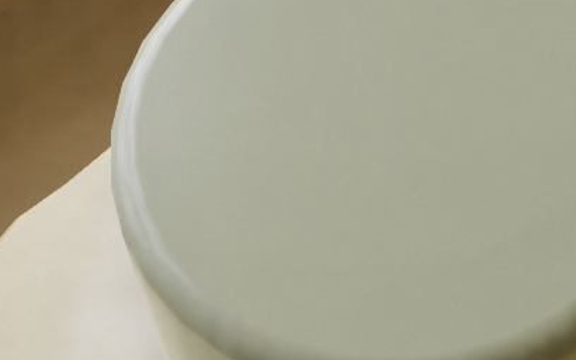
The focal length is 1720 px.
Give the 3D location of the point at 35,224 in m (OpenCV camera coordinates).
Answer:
(-0.021, 0.004, 0.146)

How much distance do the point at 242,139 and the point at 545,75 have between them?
1.9 centimetres

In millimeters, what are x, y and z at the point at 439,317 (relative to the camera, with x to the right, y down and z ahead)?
(9, 8, 97)

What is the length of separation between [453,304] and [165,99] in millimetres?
23

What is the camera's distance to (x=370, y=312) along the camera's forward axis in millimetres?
98

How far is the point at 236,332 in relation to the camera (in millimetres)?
98

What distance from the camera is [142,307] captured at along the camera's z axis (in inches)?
5.15

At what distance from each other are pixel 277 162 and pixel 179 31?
0.012 meters

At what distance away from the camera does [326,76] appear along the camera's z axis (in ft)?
0.349

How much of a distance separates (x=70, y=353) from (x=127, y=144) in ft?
0.105

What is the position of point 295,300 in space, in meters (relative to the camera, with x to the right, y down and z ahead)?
(0.000, 0.007, 0.099)

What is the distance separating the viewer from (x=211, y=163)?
0.104 meters

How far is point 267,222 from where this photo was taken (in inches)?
4.00

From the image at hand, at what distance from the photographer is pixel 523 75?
0.345ft

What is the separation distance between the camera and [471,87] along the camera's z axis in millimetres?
105

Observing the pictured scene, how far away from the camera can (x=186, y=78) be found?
0.352 ft
